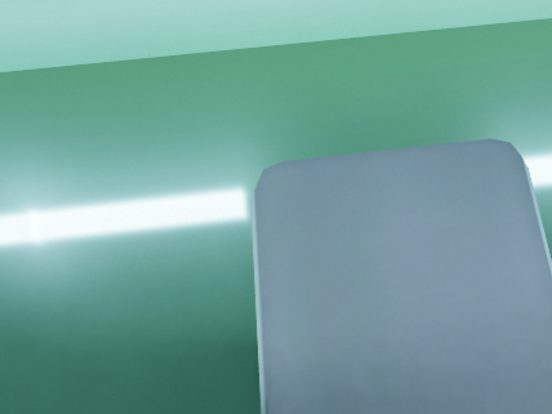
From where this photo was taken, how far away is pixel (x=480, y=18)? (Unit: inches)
7.0 inches
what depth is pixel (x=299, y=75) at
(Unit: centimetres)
17.3 centimetres
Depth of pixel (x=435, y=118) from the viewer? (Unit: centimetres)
16.3 centimetres
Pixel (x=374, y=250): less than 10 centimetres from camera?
yes
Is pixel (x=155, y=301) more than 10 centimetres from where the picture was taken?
yes
